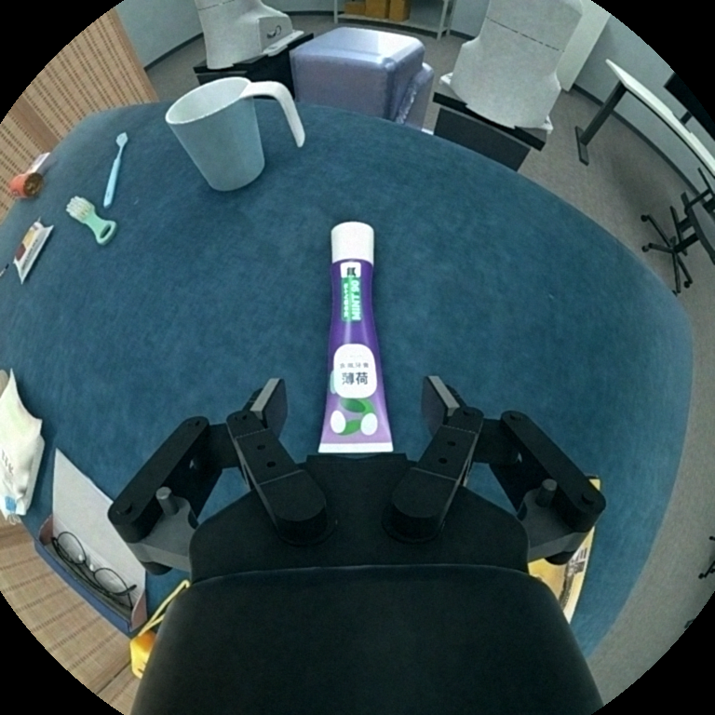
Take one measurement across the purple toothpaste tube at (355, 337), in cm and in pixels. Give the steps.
True span: about 13.6 cm
Endpoints: (355, 258), (355, 452)
Apparent span = 452 - 258 = 194 px
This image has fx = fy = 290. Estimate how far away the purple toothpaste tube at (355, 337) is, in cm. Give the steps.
Depth = focal length * true span / apparent span = 290 * 13.6 / 194 = 20.3 cm
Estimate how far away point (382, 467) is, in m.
0.08
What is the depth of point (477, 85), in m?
0.25
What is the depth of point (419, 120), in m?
0.52
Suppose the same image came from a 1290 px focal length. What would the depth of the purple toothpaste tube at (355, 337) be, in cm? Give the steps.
Depth = focal length * true span / apparent span = 1290 * 13.6 / 194 = 90.4 cm
